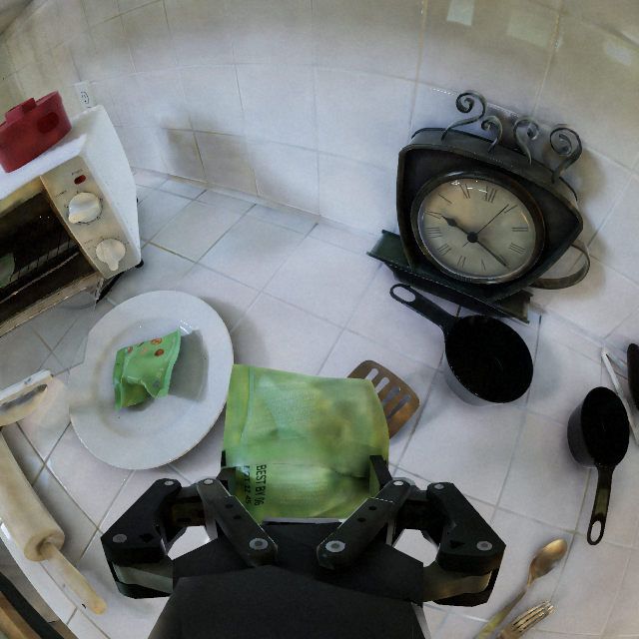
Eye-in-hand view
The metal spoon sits 27.5cm from the gripper's fingertips.
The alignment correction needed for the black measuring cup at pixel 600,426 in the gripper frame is 34.5cm right and 3.8cm down.
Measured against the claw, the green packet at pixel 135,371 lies left.
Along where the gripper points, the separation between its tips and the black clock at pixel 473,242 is 10.0cm.
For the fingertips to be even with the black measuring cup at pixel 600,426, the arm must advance 8.8cm.
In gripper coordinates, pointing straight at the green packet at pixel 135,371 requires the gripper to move up.
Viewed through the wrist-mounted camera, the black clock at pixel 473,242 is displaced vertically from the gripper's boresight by 16.5cm up.
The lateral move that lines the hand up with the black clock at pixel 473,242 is 15.8cm right.
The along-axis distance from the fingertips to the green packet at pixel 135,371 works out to 10.2cm.
